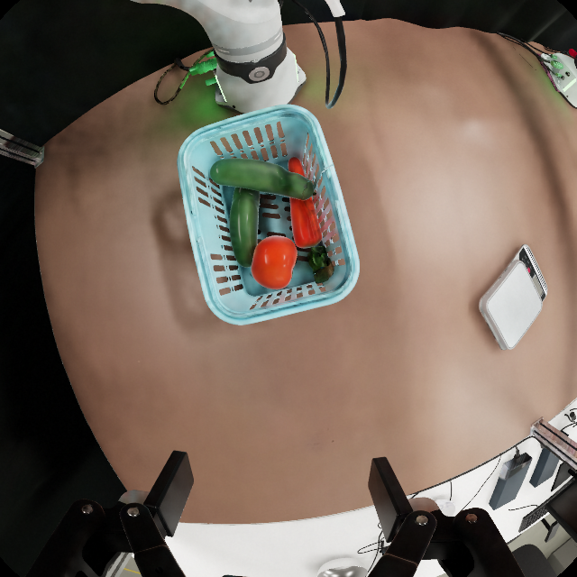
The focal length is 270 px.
How far is the power supply at 507,481 to the green cucumber at 273,179? That's roughly 965 mm.
How far is the digital scale at 512,295 to the red pepper at 303,230? That's roughly 441 mm.
How far is the blue shopping basket at 233,307 to the red tomato at 275,262? That's roughly 87 mm.
